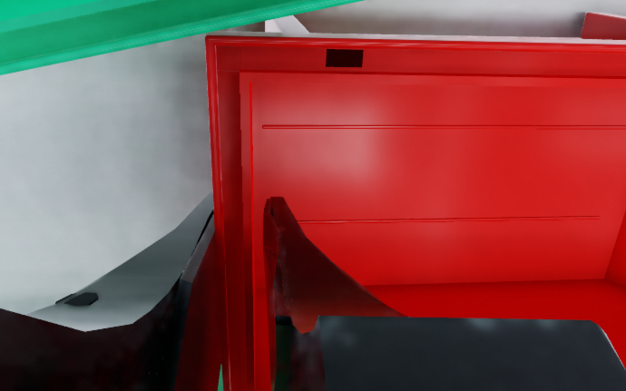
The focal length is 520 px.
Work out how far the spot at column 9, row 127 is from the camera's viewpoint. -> 16.8 cm
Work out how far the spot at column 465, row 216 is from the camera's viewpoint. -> 20.3 cm
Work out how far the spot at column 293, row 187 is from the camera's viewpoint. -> 18.8 cm
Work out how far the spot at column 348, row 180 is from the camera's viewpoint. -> 19.0 cm
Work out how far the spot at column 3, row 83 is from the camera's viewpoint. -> 16.2 cm
